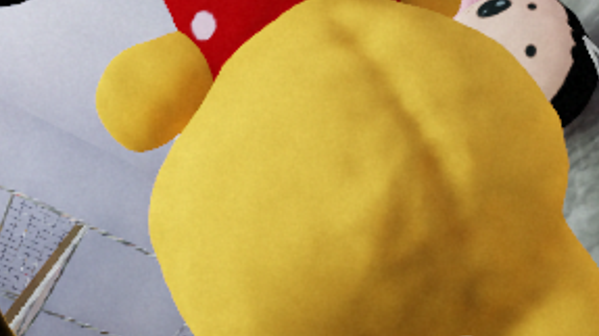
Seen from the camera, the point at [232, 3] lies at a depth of 4 in.
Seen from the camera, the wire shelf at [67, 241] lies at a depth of 15 in.
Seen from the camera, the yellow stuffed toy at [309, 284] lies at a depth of 3 in.
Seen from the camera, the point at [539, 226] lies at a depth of 3 in.
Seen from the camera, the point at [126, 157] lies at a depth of 31 in.
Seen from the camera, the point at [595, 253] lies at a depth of 8 in.
